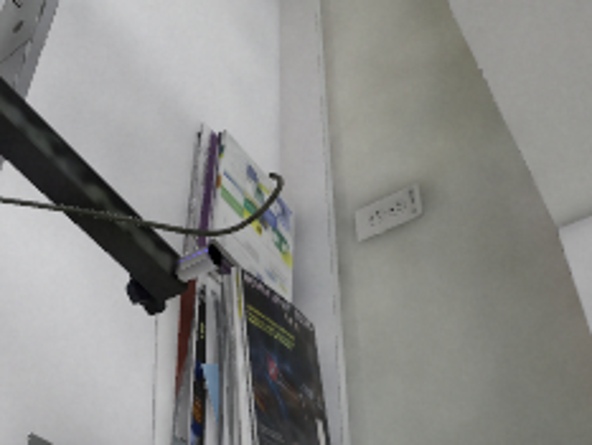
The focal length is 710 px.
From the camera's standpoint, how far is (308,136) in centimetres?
150.6

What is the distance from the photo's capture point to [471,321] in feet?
3.47

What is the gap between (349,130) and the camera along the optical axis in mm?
1492

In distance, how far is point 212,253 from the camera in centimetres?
45.2

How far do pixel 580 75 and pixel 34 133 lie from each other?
1.397 feet

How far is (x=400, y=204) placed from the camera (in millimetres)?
1274

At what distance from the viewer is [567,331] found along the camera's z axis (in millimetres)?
972

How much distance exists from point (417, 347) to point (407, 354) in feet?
0.06

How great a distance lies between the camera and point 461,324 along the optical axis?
1.06 meters

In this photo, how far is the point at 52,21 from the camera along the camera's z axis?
0.98 meters

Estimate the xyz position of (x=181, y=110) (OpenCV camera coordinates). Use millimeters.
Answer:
(-202, -186, 1215)

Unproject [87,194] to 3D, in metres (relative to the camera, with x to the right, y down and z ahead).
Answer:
(-0.126, -0.016, 0.412)

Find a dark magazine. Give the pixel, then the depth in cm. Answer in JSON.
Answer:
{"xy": [288, 375], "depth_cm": 93.5}

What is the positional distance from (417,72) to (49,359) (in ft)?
3.29
